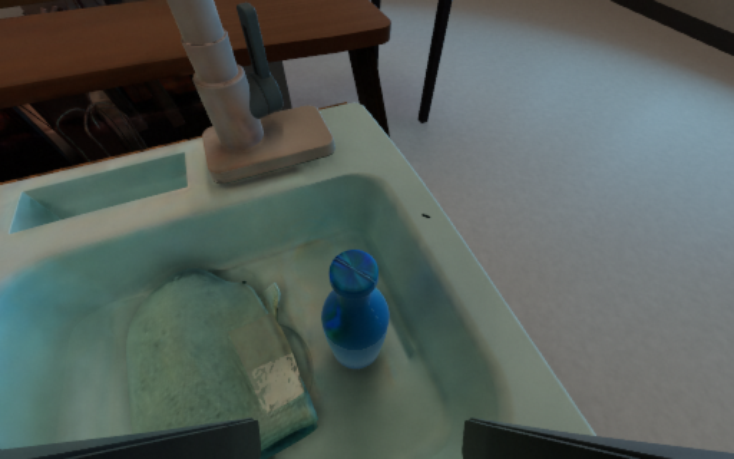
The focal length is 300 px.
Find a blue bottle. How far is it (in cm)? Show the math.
Pixel: (341, 316)
Endpoints: (324, 329), (386, 327)
Size in the image = √((386 − 324)² + (329 − 327)²) = 62 px
Actual size ≈ 2.8 cm
Distance = focal length × actual size ÷ size in the image = 300 × 2.8 ÷ 62 = 13.5 cm
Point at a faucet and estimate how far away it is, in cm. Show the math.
Pixel: (287, 142)
Endpoints: (206, 158), (328, 127)
Size in the image = √((328 − 206)² + (158 − 127)²) = 126 px
Actual size ≈ 7.9 cm
Distance = focal length × actual size ÷ size in the image = 300 × 7.9 ÷ 126 = 18.8 cm
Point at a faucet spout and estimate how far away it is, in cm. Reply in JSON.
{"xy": [225, 105], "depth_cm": 16.7}
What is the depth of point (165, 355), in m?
0.170
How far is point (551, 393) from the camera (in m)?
0.124
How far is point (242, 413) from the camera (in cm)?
16.0
